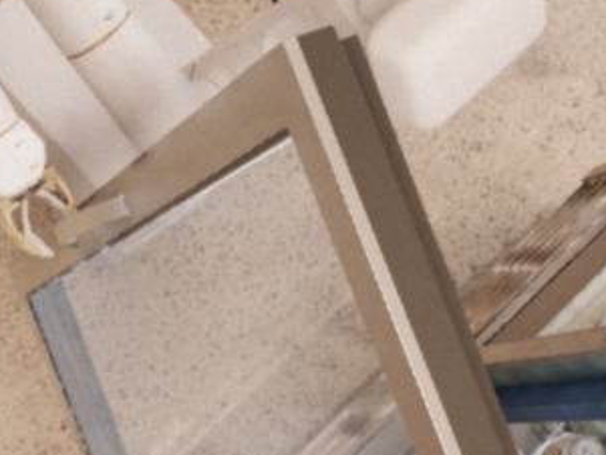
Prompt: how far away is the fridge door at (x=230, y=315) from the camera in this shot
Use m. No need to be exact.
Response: It's roughly 1.5 m from the lens.

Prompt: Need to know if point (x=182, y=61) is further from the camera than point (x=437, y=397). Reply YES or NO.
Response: YES

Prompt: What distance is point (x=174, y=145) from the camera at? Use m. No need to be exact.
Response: Looks like 1.5 m.

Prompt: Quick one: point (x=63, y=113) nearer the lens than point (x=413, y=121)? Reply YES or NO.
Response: NO

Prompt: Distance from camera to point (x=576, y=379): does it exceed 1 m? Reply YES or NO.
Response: YES

